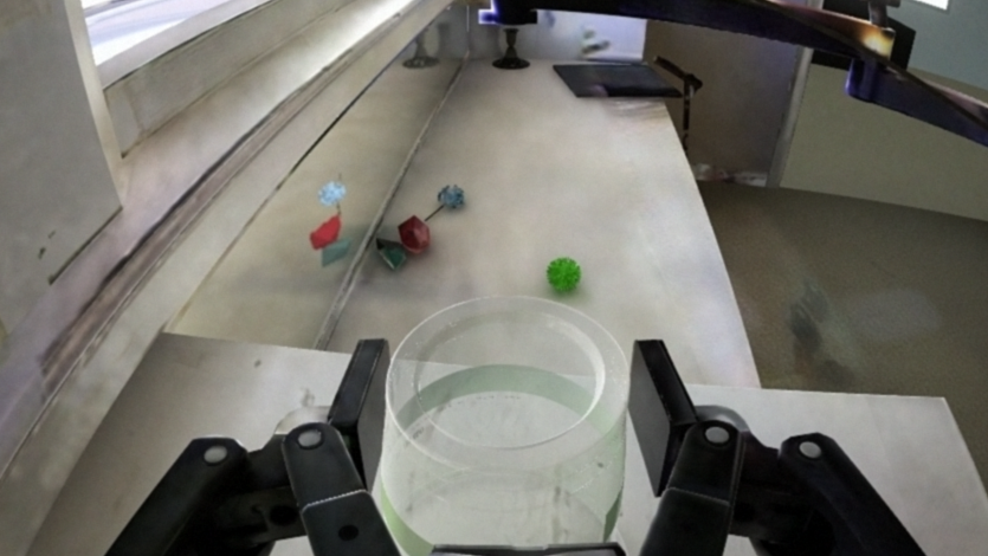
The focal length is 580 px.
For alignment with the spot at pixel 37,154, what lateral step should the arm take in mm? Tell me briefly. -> Just about 199 mm left.
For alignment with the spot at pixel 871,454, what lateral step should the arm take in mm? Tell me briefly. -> Just about 174 mm right.
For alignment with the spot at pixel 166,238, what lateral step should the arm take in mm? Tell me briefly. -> Just about 161 mm left.
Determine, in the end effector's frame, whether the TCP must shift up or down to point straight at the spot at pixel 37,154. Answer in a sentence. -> It's up.
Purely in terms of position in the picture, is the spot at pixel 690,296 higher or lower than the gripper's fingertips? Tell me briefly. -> The spot at pixel 690,296 is higher in the picture.
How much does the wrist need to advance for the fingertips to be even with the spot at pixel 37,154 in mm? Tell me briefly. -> Roughly 64 mm.
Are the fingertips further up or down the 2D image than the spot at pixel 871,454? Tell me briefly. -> In the 2D image, the fingertips appear further up.
